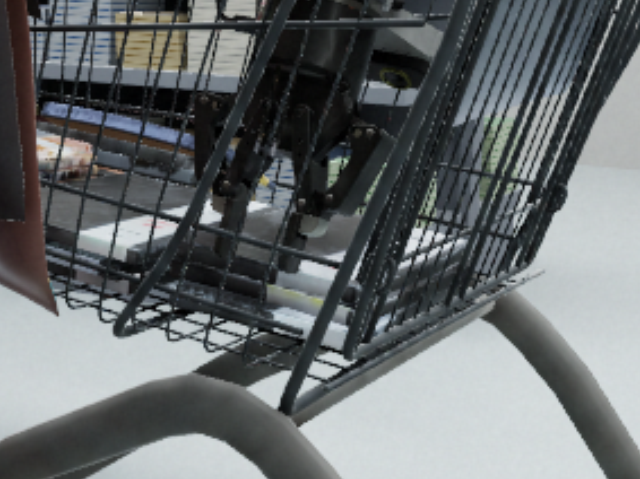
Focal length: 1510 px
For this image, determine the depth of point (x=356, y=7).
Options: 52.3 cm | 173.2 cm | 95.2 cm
95.2 cm
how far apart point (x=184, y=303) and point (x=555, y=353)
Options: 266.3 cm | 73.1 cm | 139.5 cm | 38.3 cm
38.3 cm
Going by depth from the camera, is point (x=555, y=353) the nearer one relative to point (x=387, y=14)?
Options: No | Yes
No
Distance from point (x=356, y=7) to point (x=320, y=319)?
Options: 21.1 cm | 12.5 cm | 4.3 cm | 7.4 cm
21.1 cm
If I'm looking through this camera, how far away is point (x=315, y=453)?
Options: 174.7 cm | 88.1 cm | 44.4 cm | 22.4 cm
88.1 cm
